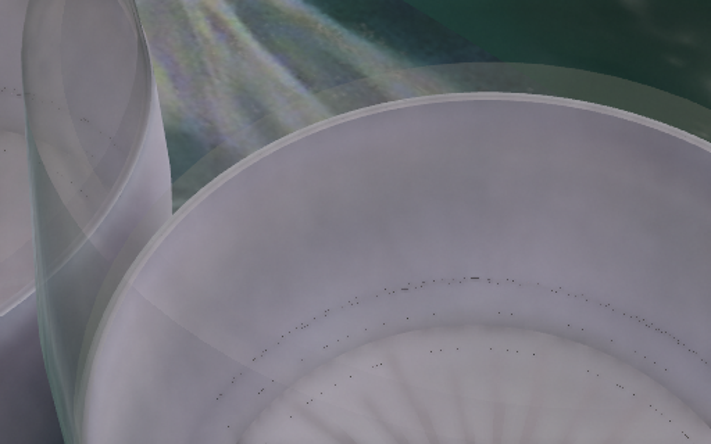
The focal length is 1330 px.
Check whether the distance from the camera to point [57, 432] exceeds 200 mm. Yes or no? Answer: Yes
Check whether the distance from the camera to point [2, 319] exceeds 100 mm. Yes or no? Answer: Yes
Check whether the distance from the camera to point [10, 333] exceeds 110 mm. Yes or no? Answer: Yes
